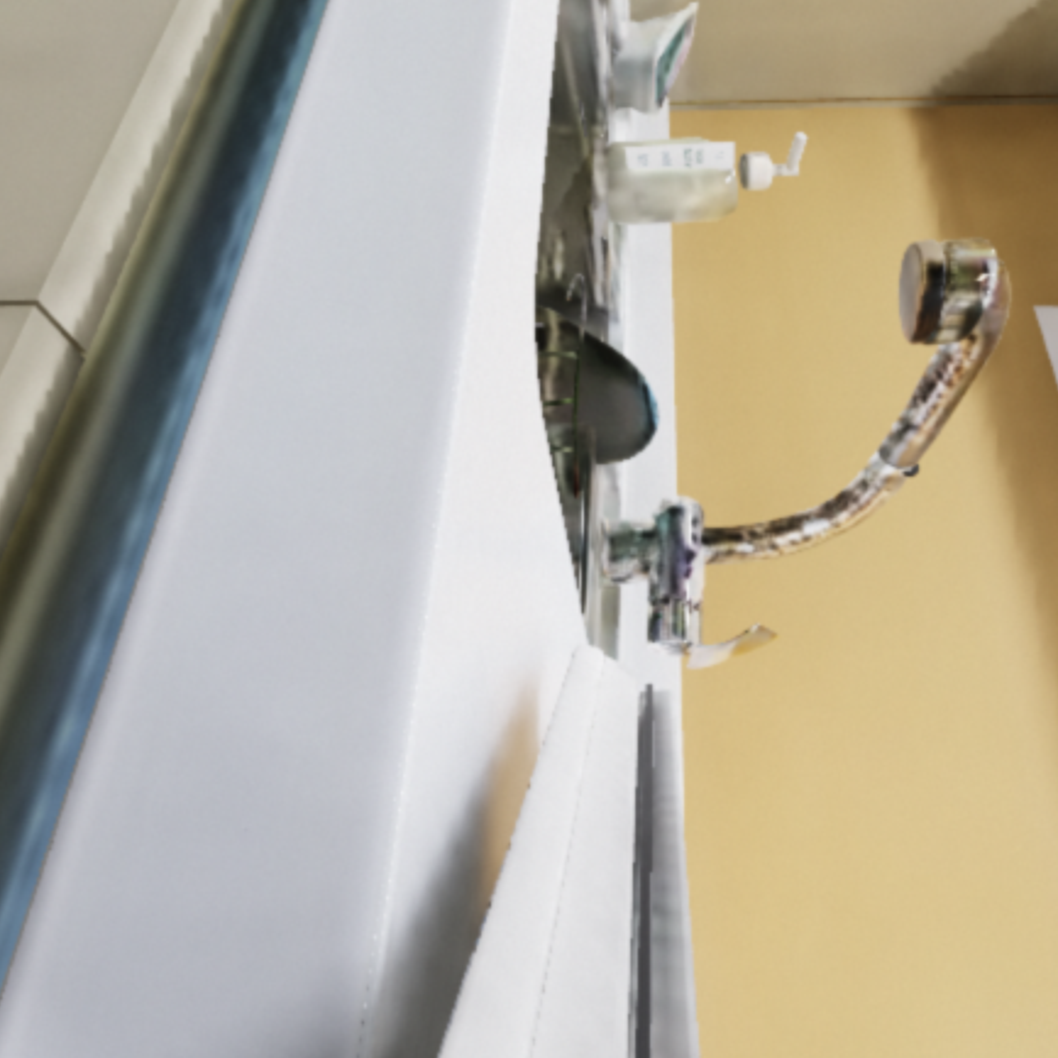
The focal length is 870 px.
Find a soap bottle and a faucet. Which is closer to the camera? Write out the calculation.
Soap bottle: pixel (680, 184), depth: about 85.5 cm
Faucet: pixel (971, 279), depth: about 49.8 cm
Depths: 49.8 < 85.5
Closer to the camera: faucet
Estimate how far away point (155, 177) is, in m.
0.225
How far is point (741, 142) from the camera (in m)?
1.156
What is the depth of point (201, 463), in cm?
14.4
